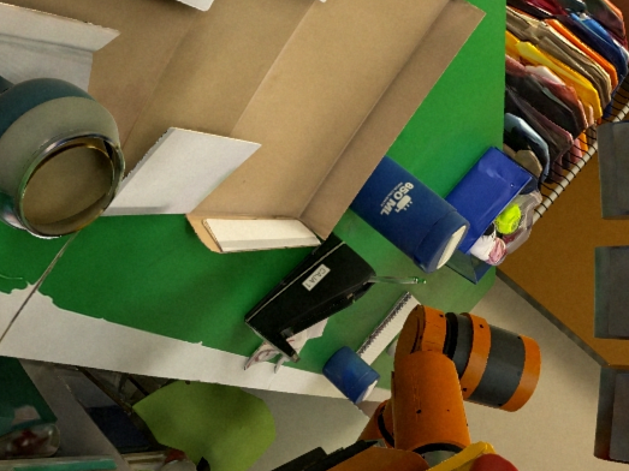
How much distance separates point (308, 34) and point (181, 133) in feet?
0.512

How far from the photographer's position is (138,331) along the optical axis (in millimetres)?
585

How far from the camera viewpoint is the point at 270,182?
0.594m

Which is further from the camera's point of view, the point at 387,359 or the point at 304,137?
the point at 387,359

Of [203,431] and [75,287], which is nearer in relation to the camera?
[75,287]

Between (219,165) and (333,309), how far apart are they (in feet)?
1.183

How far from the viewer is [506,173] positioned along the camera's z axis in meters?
1.036

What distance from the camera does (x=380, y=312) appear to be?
125.3 centimetres

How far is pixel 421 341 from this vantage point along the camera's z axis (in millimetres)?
427

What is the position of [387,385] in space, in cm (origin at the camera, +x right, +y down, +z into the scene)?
(24.8, 50.9, 195.6)

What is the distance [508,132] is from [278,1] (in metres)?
1.672

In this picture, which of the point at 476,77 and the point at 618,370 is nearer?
the point at 618,370

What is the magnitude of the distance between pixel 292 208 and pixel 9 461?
1238mm

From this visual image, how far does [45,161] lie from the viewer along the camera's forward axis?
0.850 ft

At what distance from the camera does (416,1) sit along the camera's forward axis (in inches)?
22.07

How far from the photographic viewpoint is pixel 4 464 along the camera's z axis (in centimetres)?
134.5

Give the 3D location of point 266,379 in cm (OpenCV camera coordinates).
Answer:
(-8.3, 24.1, 97.7)
